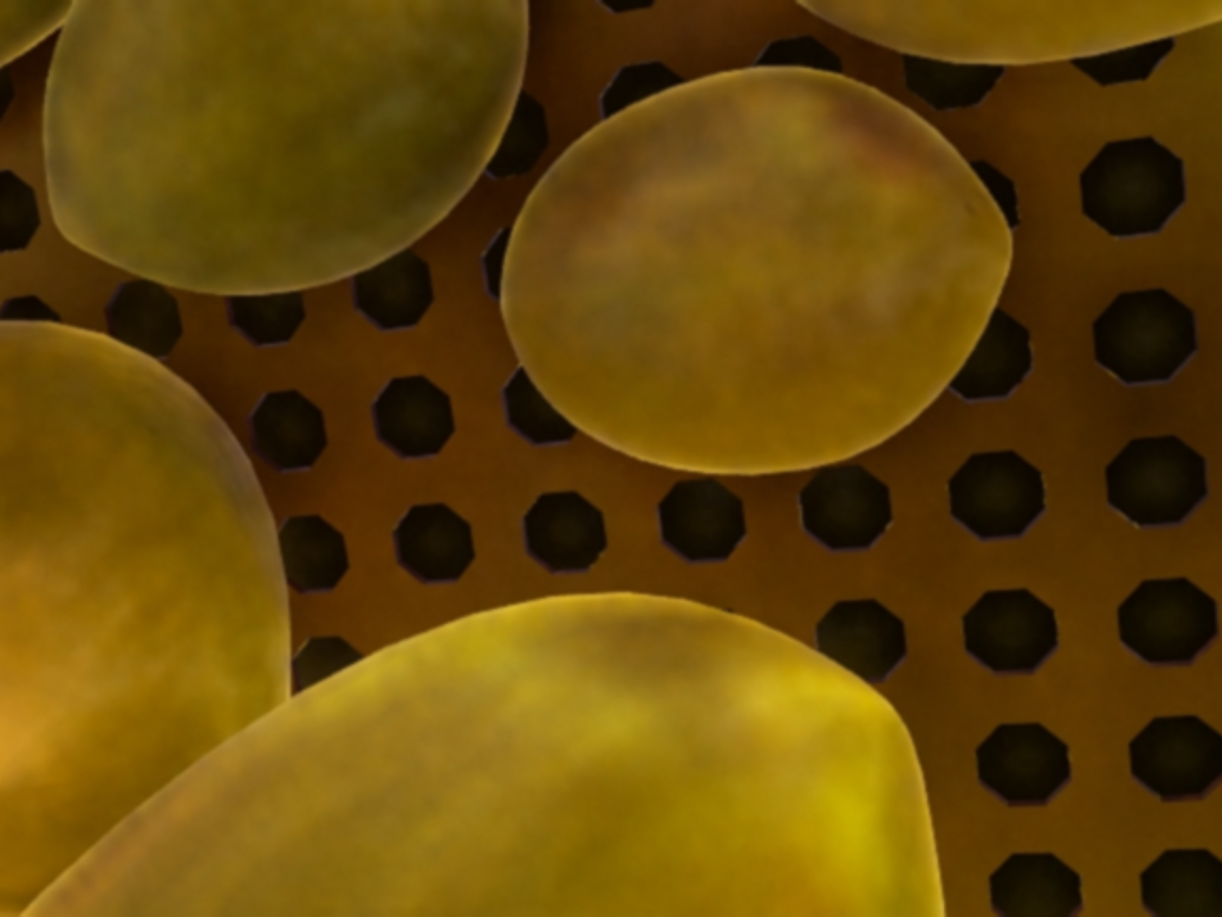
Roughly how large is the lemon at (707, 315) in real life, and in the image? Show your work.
Physical size ~ 5.1 cm
Endpoints: (589, 434), (912, 112)
Apparent size = sqrt((912 - 589)**2 + (434 - 112)**2) = 456 px
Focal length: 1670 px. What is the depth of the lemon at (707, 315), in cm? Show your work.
Distance = focal length * physical size / apparent size = 1670 * 5.1 / 456 = 18.7 cm
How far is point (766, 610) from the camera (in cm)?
23.1
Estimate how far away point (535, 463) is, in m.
0.24
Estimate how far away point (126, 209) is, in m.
0.19
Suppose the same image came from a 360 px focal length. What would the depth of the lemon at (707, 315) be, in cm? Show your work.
Distance = focal length * physical size / apparent size = 360 * 5.1 / 456 = 4.0 cm
